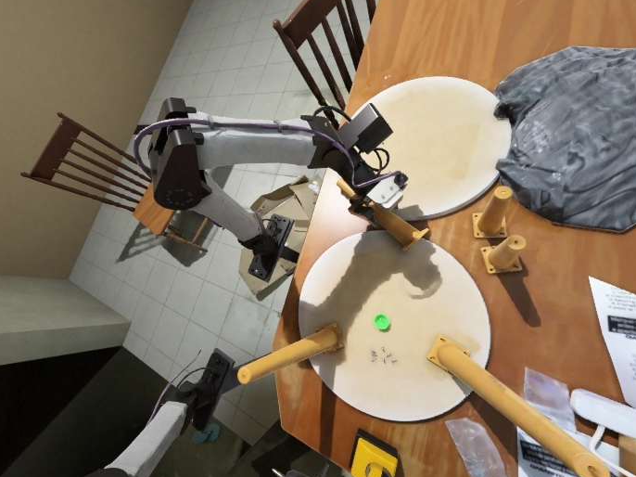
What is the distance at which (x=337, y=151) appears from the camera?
381 mm

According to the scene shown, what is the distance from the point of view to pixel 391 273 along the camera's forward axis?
55.3cm

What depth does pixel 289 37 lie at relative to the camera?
0.75 metres

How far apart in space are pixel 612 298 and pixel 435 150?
0.45 meters

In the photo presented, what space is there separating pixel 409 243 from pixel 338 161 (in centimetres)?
25.4

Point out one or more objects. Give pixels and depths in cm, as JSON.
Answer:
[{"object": "round beige tabletop", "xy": [413, 305], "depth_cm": 52.0}, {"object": "white elongated block", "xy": [584, 401], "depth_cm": 39.1}, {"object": "wooden chair", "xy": [154, 220], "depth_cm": 143.9}, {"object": "yellow leg", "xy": [506, 249], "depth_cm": 36.7}]

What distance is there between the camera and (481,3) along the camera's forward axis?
2.259 ft

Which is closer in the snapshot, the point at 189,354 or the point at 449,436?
the point at 449,436

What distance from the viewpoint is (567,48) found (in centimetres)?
56.7

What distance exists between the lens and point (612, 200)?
0.45 meters

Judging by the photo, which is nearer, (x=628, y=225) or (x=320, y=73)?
(x=628, y=225)

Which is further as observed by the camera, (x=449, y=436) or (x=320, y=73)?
(x=320, y=73)

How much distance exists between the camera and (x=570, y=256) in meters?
0.47

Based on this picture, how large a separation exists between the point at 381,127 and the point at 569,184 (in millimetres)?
399

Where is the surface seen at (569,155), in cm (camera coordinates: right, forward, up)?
(49.1, 46.5, 16.2)

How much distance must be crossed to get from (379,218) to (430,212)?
0.408ft

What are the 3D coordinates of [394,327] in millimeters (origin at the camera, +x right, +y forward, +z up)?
(176, 520, -209)

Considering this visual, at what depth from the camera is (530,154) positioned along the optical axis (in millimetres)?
507
